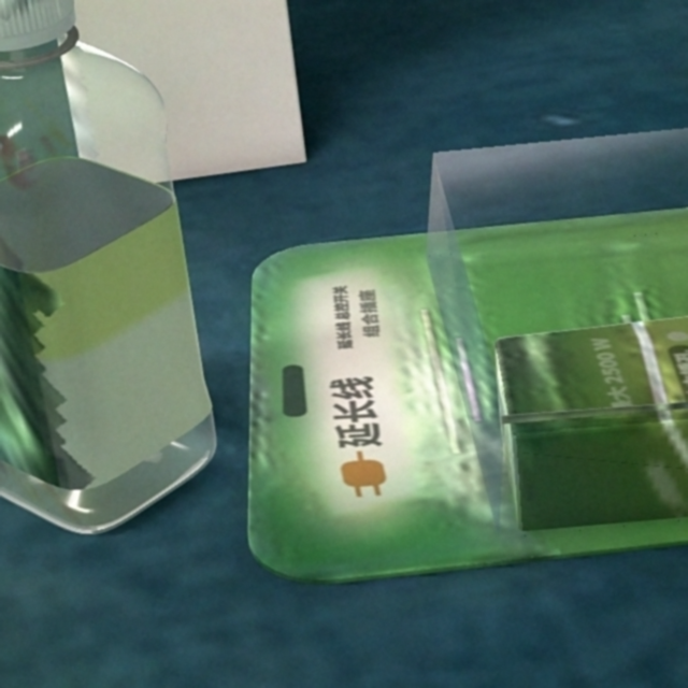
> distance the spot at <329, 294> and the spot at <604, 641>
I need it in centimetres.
Roughly 20.0 cm
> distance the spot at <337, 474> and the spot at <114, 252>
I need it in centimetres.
Roughly 9.8 cm
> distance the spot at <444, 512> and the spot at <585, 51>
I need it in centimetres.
Roughly 31.9 cm
